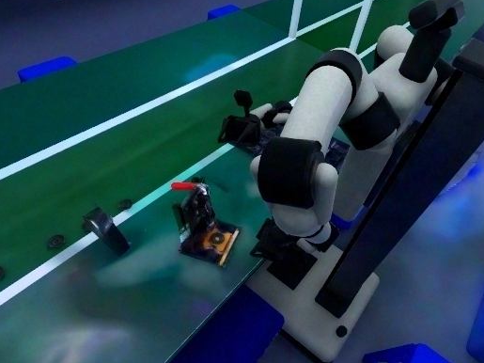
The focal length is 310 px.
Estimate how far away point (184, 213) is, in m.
0.74
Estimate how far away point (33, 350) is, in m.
0.68
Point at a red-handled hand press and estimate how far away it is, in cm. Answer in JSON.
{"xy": [199, 229], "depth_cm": 91.2}
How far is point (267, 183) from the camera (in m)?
0.38
